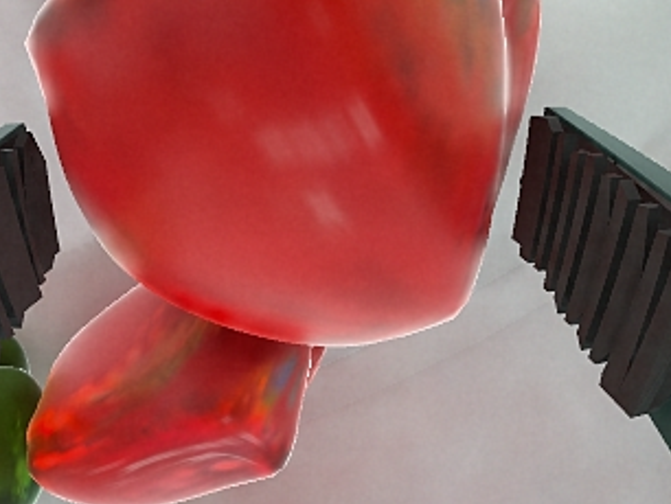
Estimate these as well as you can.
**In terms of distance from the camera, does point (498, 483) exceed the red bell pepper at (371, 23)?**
Yep.

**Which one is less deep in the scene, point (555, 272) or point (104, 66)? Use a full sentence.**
Of point (555, 272) and point (104, 66), the one in front from the camera's view is point (104, 66).

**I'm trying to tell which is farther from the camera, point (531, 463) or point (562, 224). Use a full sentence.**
From the camera's viewpoint, the farther of point (531, 463) and point (562, 224) is point (531, 463).

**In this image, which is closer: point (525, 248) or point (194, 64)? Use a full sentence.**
Depth-wise, of point (525, 248) and point (194, 64), the nearer is point (194, 64).

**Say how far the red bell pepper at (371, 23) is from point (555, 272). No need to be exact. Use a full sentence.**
The estimated distance from point (555, 272) to the red bell pepper at (371, 23) is 5 cm.

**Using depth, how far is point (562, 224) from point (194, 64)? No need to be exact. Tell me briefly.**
Straight-line distance, point (562, 224) to point (194, 64): 5 cm.

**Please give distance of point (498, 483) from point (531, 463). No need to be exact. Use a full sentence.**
A straight line from point (498, 483) to point (531, 463) would be 1 cm long.

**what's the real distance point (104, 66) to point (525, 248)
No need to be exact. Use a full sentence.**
As the crow flies, point (104, 66) to point (525, 248) is 7 cm.

